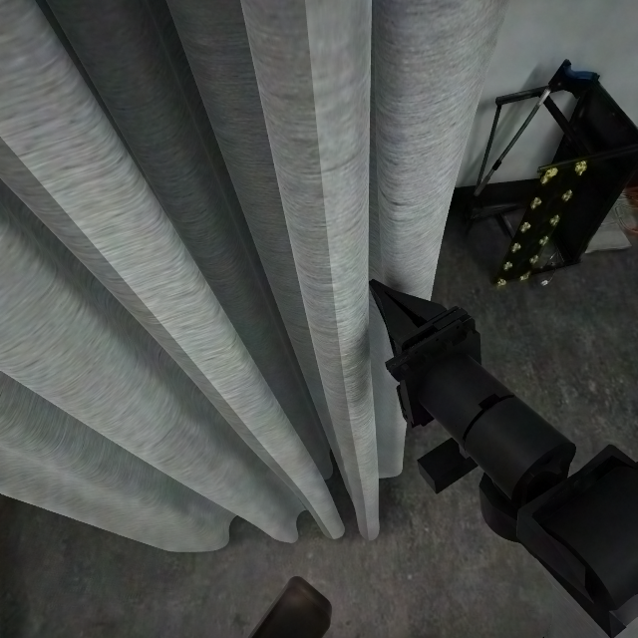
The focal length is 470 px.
### distance point (541, 141) and point (158, 391)
Report lengths in centimeters.
182.1 cm

### Find the distance between point (541, 141) and the camera. Report lengths in centimeters.
182.6 cm

### What depth does the camera see point (299, 458) at? Report lengths in centimeters.
81.7 cm

